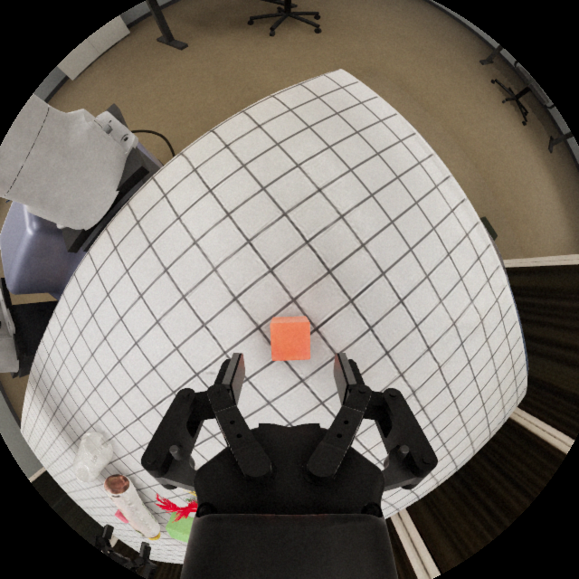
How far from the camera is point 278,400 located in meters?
0.231

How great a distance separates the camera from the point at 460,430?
0.239 m

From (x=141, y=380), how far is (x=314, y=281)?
251 millimetres

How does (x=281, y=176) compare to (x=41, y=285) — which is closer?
(x=281, y=176)

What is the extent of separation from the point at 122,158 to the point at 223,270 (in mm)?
211

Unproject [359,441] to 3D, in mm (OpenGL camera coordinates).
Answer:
(92, -200, -235)

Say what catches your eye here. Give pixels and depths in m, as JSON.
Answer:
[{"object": "white drink bottle", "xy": [128, 483], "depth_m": 0.216}, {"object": "feathered toy", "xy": [187, 509], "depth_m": 0.187}, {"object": "orange cube", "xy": [293, 343], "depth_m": 0.194}, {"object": "clear plastic bottle", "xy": [97, 448], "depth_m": 0.197}]

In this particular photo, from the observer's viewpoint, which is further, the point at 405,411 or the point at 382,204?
the point at 382,204

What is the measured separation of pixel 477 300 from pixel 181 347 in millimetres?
387

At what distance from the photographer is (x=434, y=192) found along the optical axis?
0.226 m

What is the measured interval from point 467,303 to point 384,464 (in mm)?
252

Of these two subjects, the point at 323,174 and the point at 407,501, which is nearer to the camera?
the point at 323,174

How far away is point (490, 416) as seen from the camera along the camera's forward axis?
0.789 feet

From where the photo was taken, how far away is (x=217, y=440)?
0.232 metres

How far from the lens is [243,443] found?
0.080 metres

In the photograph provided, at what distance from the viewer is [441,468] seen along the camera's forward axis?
0.793 feet

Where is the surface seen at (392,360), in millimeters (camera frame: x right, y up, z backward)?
(120, -83, -231)

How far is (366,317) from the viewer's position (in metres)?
0.229
